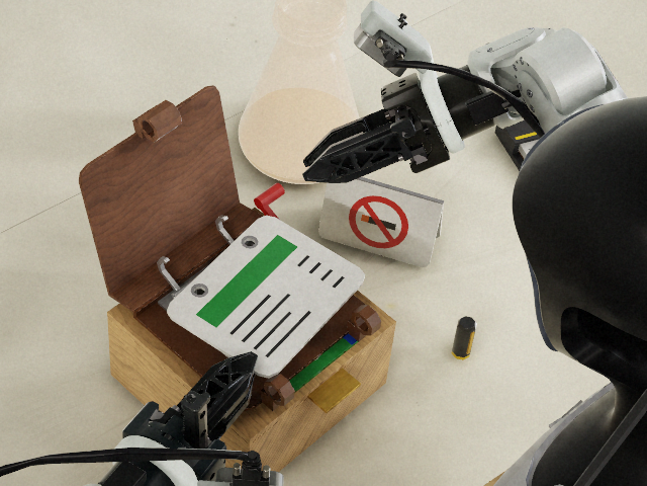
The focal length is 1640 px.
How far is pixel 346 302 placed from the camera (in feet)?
3.792

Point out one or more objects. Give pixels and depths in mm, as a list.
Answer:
- folded card (355, 217): 1280 mm
- cap (460, 351): 1227 mm
- white rectangular card (264, 277): 1131 mm
- green triangular prism (338, 348): 1133 mm

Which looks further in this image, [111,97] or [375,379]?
[111,97]

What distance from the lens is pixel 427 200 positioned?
1.252 m

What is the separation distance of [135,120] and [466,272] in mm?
325

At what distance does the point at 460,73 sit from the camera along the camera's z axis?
110.0cm

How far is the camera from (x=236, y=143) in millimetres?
1360

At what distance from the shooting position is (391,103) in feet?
3.823

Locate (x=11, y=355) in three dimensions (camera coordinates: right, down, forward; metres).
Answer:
(-0.231, 0.083, 1.210)

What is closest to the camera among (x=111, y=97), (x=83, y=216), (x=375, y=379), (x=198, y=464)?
(x=198, y=464)

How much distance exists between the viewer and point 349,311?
1.151m

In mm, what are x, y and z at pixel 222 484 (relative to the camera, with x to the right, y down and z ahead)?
(-61, 147, 997)

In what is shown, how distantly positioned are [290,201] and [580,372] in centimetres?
27.1

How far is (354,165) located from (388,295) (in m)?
0.142

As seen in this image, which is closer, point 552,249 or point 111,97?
point 552,249

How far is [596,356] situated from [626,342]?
2.5cm

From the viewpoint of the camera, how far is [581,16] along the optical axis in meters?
1.488

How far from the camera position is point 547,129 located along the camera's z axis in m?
1.119
